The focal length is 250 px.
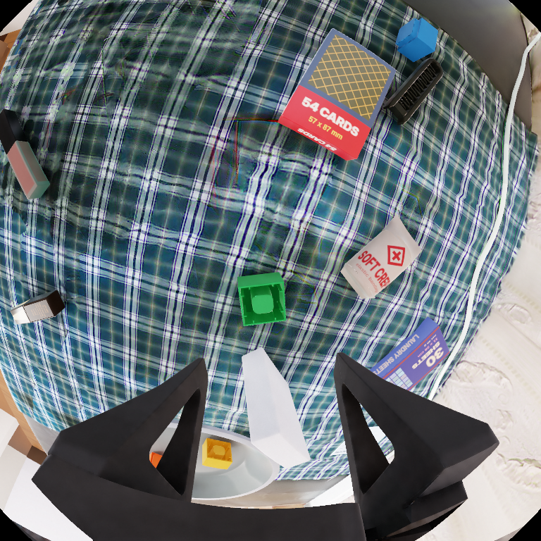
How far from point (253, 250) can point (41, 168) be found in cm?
19.7

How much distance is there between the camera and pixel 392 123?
0.164 m

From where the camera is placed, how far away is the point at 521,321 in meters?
0.182

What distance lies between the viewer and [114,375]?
0.207 m

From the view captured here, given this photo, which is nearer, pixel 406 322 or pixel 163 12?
pixel 163 12

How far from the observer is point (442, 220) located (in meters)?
0.195

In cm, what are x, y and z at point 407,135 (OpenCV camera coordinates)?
(11.7, -11.5, 16.8)

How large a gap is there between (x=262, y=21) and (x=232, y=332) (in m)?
0.259

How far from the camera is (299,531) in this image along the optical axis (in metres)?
0.025

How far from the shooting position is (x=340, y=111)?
13.9cm

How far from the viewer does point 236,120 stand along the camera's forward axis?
5.93 inches

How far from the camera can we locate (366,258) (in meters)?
0.170

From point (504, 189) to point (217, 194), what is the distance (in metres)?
0.320

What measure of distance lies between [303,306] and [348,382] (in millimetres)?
121

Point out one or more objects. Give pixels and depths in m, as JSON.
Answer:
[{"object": "black hair clip", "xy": [433, 74], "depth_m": 0.139}, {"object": "yellow toy brick", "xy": [215, 456], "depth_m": 0.228}, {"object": "white block", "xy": [280, 419], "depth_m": 0.142}, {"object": "white cord", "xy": [485, 252], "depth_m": 0.212}, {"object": "green toy brick", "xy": [269, 294], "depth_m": 0.170}, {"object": "blue box", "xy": [399, 363], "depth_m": 0.222}]

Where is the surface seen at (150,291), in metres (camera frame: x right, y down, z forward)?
(-0.096, 0.017, 0.183)

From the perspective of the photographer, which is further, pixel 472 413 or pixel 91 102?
pixel 472 413
